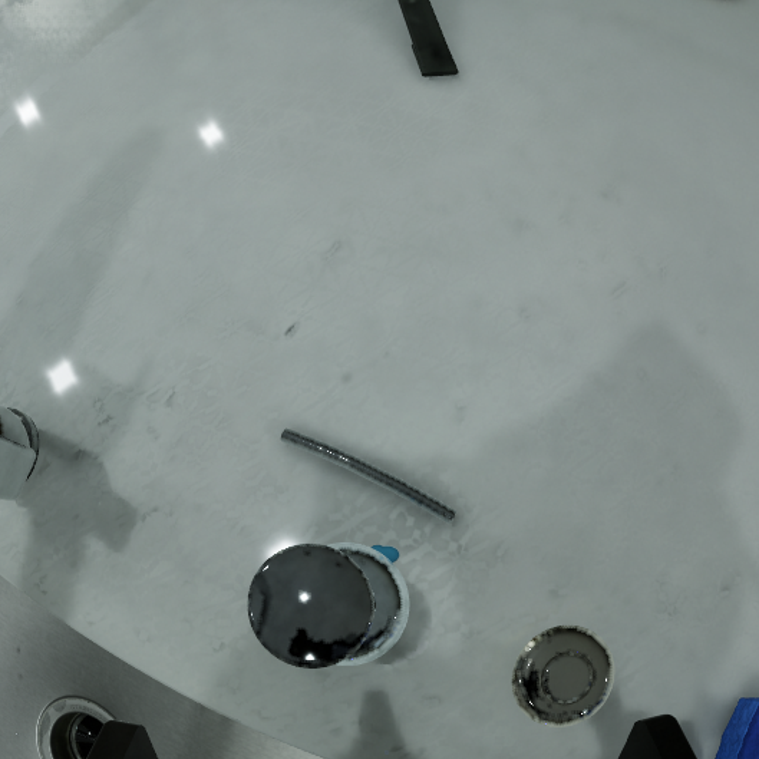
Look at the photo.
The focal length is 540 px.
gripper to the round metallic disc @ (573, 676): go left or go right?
right

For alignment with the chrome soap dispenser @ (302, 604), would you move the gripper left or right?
left

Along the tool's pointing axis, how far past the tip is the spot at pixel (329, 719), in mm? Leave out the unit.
86

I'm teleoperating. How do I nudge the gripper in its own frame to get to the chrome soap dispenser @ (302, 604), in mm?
left 25, then down 11, then forward 53

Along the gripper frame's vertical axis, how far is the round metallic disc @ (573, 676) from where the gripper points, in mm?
down 85

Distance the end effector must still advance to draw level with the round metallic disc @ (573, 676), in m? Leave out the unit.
0.088

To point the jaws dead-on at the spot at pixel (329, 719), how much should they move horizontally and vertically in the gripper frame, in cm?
left 2.5, then down 10.3

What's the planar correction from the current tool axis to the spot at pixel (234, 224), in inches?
left 3.6, then up 4.0

